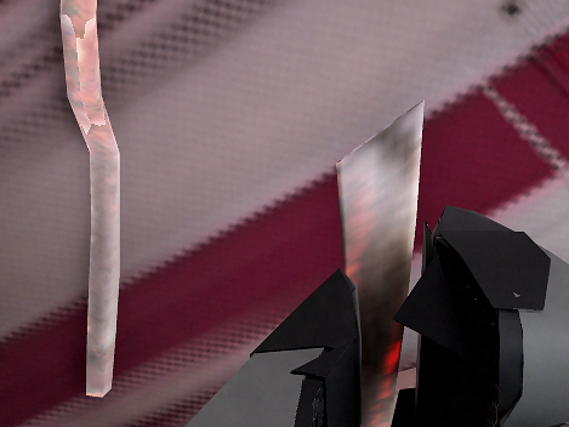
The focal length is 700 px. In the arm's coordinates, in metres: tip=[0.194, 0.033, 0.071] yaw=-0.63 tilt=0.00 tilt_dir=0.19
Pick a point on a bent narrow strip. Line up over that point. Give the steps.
Bent narrow strip: pixel (85, 27)
Spot straight below the gripper: (374, 204)
Error right in the image ≈ -0.054 m
Error up in the image ≈ 0.041 m
Image right, in the arm's axes = (cos(yaw), sin(yaw)) = (cos(-0.63), sin(-0.63)) = (0.808, -0.589)
Image up, in the arm's axes = (-sin(yaw), cos(yaw)) = (0.589, 0.808)
Move = error right × image right + error up × image up = -0.054 × (0.808, -0.589) + 0.041 × (0.589, 0.808) = (-0.019, 0.065) m
New position = tip + move = (0.194, 0.033) + (-0.019, 0.065) = (0.175, 0.098) m
Distance to move = √((-0.019)² + 0.065²) = 0.068 m
Lined up already (within 0.02 m)? 0.068 ≥ 0.02, so no
